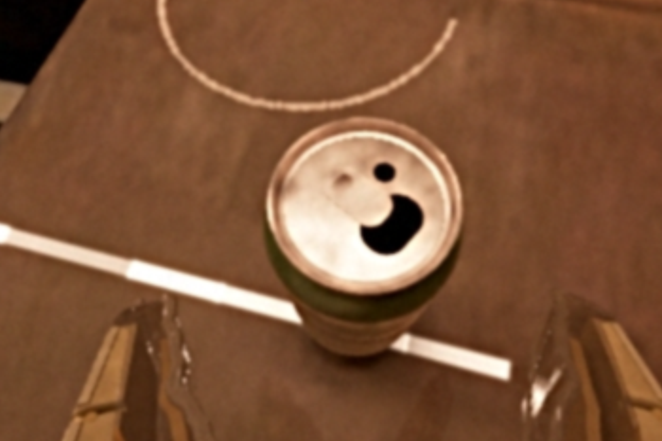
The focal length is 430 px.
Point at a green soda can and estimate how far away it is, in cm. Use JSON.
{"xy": [390, 258], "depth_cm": 12.2}
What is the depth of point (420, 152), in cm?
13.6
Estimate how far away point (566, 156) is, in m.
0.274
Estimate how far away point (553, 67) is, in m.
0.304
